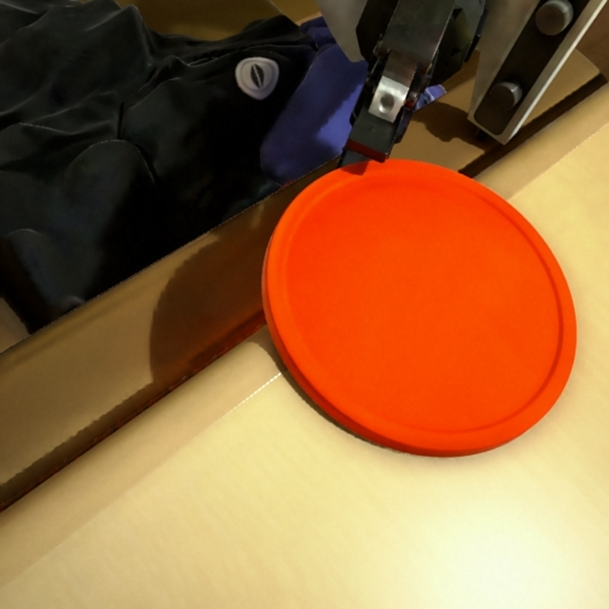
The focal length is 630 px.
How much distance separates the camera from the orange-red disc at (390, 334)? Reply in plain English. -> Around 29 centimetres.
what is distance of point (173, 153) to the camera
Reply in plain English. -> Estimated at 55 centimetres.
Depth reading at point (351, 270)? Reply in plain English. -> About 30 centimetres from the camera.
